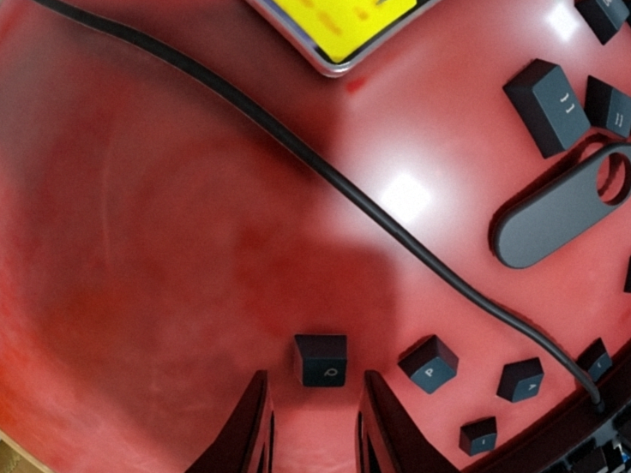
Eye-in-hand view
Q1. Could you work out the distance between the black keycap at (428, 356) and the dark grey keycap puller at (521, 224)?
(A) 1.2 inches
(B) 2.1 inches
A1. B

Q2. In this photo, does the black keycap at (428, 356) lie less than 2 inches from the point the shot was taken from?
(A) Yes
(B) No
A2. B

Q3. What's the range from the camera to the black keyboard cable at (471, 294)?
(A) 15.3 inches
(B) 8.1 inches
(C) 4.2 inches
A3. C

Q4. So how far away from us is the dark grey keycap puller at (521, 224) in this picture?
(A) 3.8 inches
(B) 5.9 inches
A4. A

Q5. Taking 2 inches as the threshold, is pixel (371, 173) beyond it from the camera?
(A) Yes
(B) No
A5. A

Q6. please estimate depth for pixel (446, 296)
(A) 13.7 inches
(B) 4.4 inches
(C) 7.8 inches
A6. B

